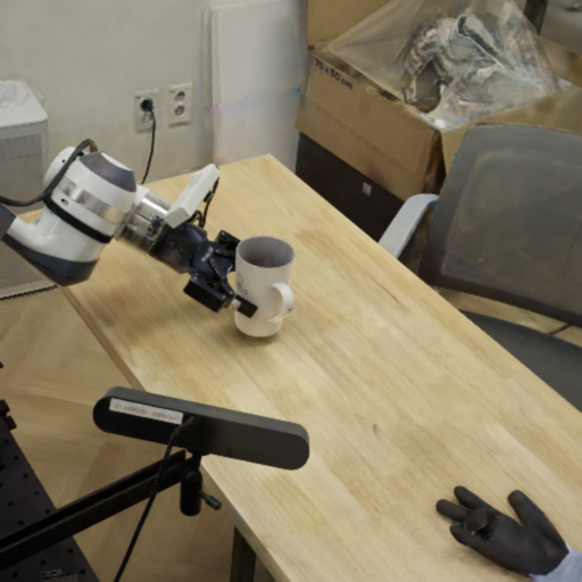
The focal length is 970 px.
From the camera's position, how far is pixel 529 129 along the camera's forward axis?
1771 mm

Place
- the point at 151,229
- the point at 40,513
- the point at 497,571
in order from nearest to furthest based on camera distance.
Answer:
the point at 40,513 < the point at 497,571 < the point at 151,229

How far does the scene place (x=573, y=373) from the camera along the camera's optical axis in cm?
178.9

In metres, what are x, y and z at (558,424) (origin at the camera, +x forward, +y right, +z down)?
(1.341, 0.371, 0.185)

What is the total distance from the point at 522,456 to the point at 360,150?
1.478 m

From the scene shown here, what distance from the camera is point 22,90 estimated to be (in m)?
2.369

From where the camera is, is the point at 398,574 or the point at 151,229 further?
the point at 151,229

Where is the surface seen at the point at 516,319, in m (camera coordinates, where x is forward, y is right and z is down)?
(2.658, 0.619, 0.079)

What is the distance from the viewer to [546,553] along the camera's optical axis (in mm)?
1138

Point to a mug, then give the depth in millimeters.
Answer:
(268, 257), 1413 millimeters

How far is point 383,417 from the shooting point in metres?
1.321

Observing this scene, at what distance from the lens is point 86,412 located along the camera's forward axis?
7.296 ft

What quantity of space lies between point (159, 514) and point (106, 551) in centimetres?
13.9

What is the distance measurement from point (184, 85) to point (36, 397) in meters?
1.068

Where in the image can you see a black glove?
(504,534)

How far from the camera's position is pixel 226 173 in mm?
1805

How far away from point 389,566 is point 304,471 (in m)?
0.170

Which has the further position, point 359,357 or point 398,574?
point 359,357

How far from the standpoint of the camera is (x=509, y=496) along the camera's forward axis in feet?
3.995
